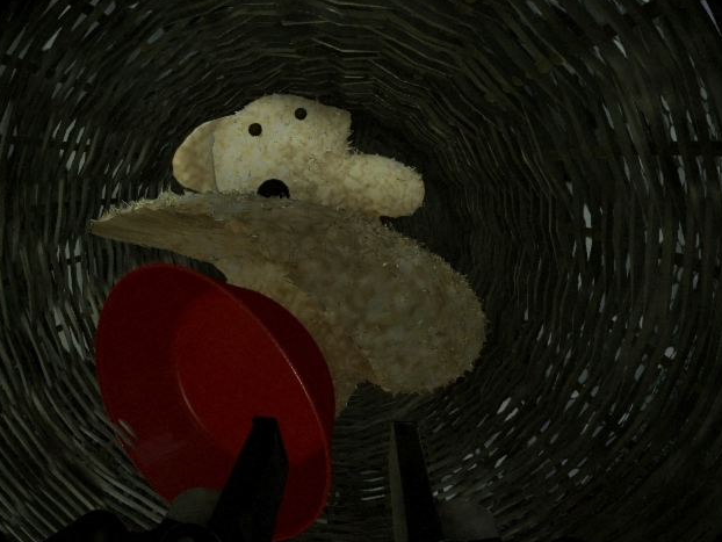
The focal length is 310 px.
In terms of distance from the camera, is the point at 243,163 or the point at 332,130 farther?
the point at 332,130

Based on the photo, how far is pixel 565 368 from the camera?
3.52 inches

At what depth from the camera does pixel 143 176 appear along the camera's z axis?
12.3 cm

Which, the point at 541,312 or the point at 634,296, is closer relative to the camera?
the point at 634,296

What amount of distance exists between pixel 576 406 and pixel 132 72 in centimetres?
19.2

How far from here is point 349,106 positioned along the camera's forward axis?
0.15 m

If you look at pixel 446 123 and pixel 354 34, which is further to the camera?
pixel 446 123

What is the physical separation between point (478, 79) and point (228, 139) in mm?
93

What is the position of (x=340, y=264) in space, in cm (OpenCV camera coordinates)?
(-0.5, -0.2, 7.1)

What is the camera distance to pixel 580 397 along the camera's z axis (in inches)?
3.13

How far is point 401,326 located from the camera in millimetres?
74

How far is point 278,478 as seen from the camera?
6.4cm

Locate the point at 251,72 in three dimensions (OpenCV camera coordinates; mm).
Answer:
(-46, -84, 105)

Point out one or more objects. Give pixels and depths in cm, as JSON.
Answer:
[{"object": "cream plush toy", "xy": [317, 223], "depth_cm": 7.6}, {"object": "wicker basket", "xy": [370, 64], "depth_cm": 10.1}]

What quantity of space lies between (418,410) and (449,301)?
0.10 m

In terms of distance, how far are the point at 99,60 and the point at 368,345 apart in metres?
0.12

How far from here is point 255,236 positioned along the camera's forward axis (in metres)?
0.07

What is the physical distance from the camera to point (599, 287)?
7.6cm
